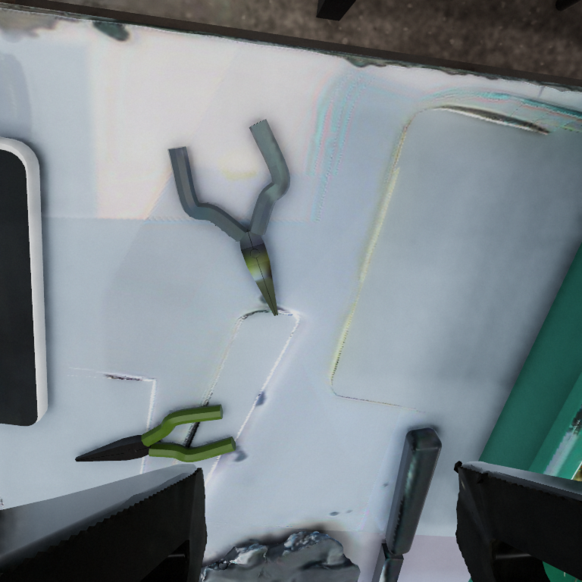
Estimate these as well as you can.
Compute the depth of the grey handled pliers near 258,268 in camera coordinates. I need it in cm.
I'd say 23.0 centimeters.
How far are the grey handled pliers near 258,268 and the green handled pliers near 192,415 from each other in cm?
That's roughly 10.7 centimeters.
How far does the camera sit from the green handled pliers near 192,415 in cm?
26.8 centimeters, roughly.
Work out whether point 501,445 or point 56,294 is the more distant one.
Point 501,445 is further.
